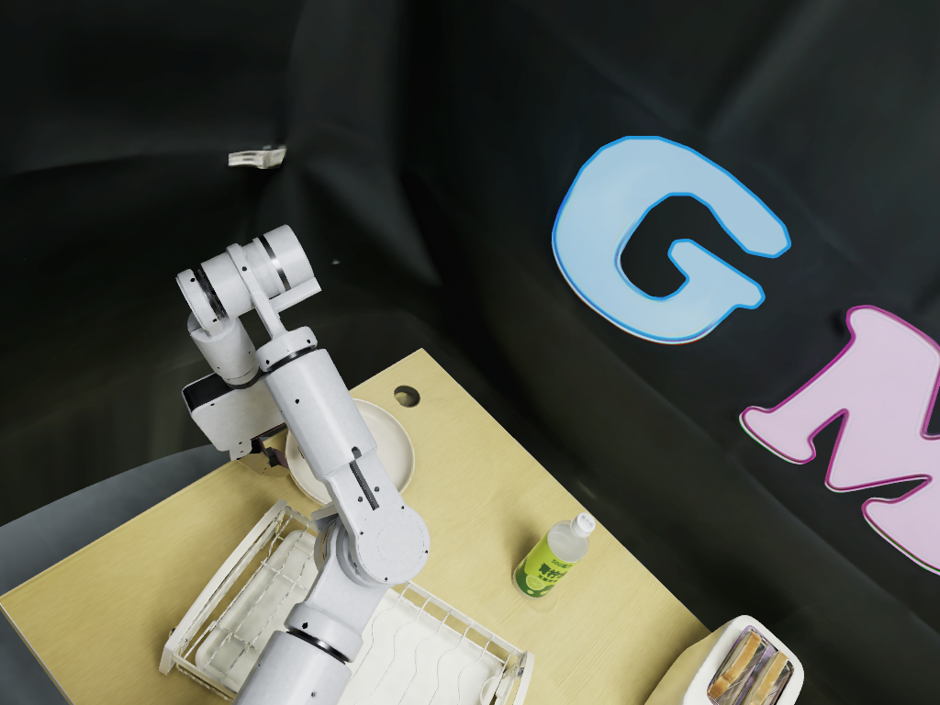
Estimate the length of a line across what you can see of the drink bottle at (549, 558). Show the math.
Physical size ≈ 6.1 cm
Edges: (536, 545), (565, 574)
Size in pixels = √((565 − 536)² + (574 − 545)²) = 41 px
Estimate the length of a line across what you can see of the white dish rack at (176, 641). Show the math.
Physical size ≈ 26.0 cm
Edges: (192, 679), (305, 515)
Size in pixels = √((305 − 192)² + (679 − 515)²) = 199 px
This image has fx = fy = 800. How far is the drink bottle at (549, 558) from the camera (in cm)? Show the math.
Distance = focal length × physical size ÷ size in pixels = 800 × 6.1 ÷ 41 = 119.0 cm
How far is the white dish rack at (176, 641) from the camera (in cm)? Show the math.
Distance = focal length × physical size ÷ size in pixels = 800 × 26.0 ÷ 199 = 104.5 cm
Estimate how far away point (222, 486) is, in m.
1.22
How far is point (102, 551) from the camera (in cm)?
110.3
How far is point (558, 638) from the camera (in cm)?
125.3
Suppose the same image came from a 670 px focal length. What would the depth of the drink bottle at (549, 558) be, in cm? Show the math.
Distance = focal length × physical size ÷ size in pixels = 670 × 6.1 ÷ 41 = 99.7 cm
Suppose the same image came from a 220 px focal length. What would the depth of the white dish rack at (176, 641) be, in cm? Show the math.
Distance = focal length × physical size ÷ size in pixels = 220 × 26.0 ÷ 199 = 28.7 cm
